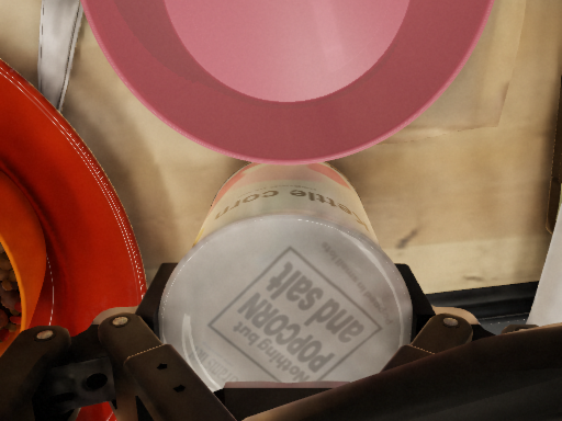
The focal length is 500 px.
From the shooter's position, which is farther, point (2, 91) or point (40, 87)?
point (40, 87)

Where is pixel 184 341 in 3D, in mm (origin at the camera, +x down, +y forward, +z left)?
(40, 154, 30)

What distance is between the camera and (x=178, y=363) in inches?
4.49

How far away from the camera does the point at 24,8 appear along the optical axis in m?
0.202

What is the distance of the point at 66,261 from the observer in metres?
0.227

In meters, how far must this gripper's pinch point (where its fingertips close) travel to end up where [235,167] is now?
0.059

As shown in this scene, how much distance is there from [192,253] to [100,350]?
1.39 inches

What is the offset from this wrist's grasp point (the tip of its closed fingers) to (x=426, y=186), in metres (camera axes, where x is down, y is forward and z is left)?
(-0.036, 0.035, -0.065)

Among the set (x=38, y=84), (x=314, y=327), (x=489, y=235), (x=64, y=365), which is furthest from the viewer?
(x=489, y=235)

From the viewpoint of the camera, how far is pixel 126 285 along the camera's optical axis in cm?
21.8

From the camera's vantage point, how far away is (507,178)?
0.226m

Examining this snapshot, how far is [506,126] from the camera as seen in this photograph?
21.8 cm

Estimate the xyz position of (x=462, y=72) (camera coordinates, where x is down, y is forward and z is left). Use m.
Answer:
(-0.058, 0.209, -0.076)

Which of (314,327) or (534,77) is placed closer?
(314,327)

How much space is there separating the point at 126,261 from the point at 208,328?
75 mm

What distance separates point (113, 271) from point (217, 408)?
13.3 cm

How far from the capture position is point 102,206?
0.205 meters

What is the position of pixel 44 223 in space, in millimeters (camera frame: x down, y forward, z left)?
(6, 226, 107)

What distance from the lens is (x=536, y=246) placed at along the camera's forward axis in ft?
0.781

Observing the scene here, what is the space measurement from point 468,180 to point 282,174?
9.3 cm

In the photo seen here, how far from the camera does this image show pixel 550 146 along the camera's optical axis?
0.221 m

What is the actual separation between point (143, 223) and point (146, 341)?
0.374ft

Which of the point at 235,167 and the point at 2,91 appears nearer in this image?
the point at 2,91

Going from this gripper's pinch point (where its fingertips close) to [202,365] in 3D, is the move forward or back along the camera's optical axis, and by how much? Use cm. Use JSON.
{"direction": "back", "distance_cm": 3.6}

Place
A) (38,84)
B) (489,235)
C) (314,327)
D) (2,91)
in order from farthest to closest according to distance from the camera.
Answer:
(489,235)
(38,84)
(2,91)
(314,327)

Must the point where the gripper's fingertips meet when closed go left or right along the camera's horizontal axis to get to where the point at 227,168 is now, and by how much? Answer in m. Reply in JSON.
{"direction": "left", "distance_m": 0.025}

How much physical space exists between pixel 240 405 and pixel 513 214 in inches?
6.81
